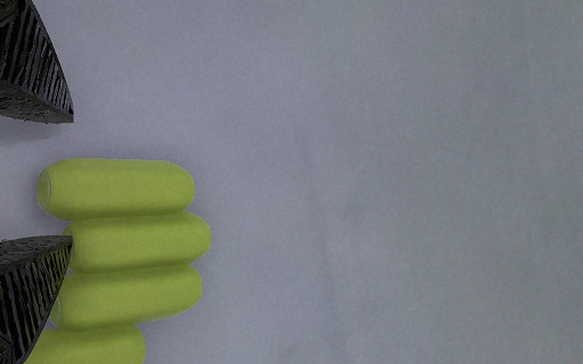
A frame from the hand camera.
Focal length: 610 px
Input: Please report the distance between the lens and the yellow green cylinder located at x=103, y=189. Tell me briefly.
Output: I'd estimate 19.6 cm.
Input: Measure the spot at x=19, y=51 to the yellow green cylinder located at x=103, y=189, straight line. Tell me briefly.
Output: It's about 5.8 cm.
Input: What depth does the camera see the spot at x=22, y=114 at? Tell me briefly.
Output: Close to 17.6 cm.
